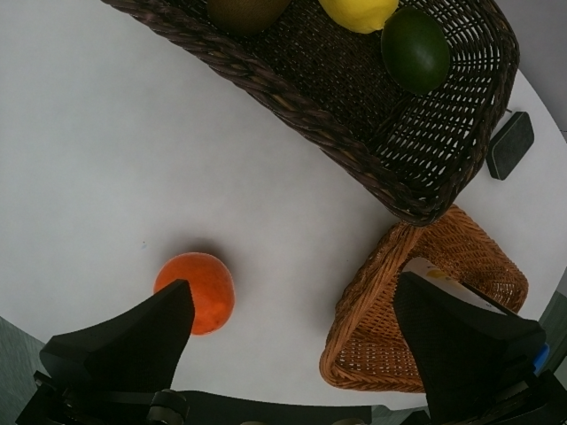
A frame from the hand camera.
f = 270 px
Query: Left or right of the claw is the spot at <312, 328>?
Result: right
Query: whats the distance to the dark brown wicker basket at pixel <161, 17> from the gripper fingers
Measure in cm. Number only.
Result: 14.9
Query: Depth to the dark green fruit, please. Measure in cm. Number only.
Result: 15.5
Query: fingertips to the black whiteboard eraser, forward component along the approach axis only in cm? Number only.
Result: 16.2
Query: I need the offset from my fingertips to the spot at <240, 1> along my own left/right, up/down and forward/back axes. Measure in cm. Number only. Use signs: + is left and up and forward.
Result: [+3.3, +16.0, +6.6]
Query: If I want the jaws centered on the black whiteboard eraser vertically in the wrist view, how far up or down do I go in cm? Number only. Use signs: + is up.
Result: +7.6
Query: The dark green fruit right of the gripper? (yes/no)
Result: Yes.
